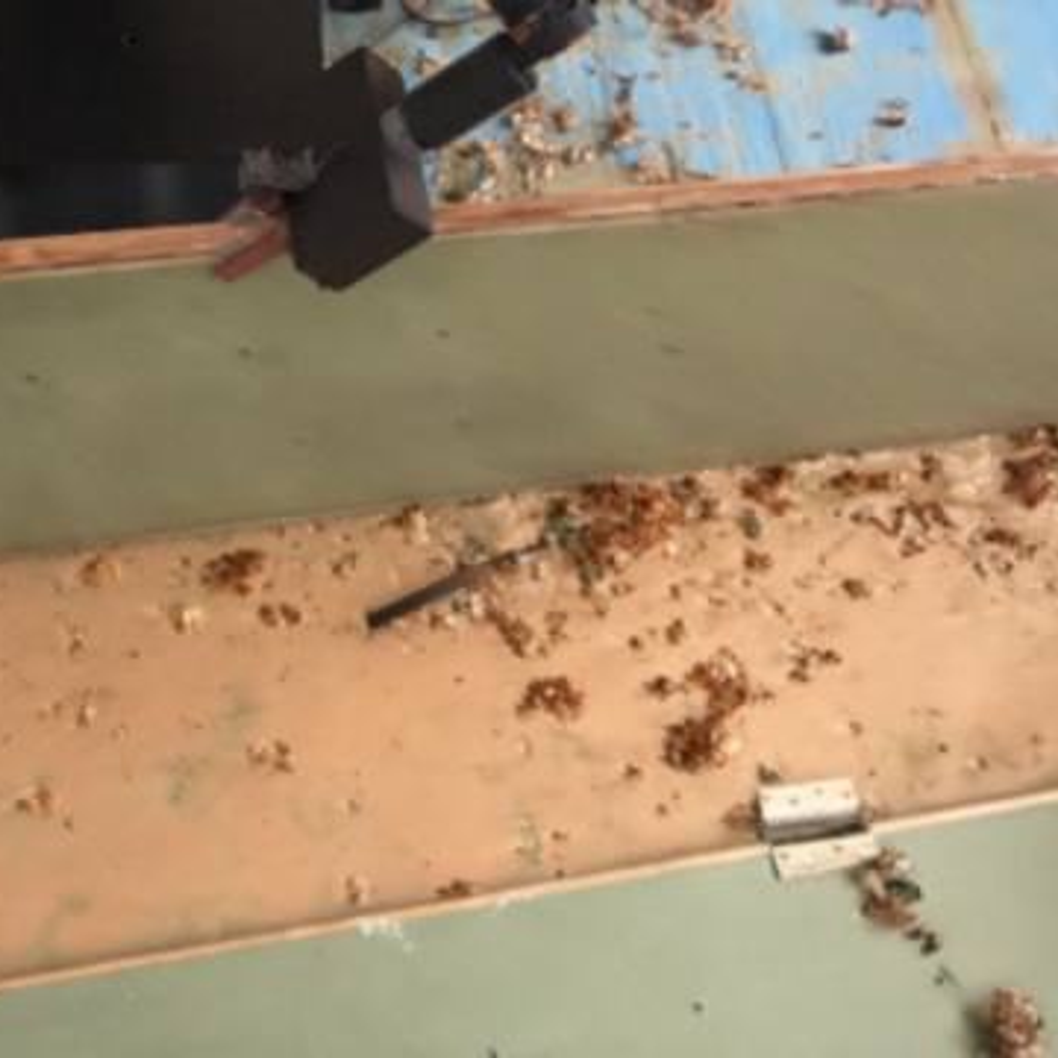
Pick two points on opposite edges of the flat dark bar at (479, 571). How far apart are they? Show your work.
True span ≈ 18.8 cm
Edges: (367, 623), (546, 540)
Apparent span = sqrt((546 - 367)^2 + (623 - 540)^2) = 197 px
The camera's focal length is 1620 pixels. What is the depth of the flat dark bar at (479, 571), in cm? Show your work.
Distance from the camera = focal length * true span / apparent span = 1620 * 18.8 / 197 = 154.6 cm
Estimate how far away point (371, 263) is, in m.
1.092
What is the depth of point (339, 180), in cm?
107.9
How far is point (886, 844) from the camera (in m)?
1.404
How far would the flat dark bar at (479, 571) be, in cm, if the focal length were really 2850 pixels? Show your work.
Distance from the camera = focal length * true span / apparent span = 2850 * 18.8 / 197 = 272.0 cm
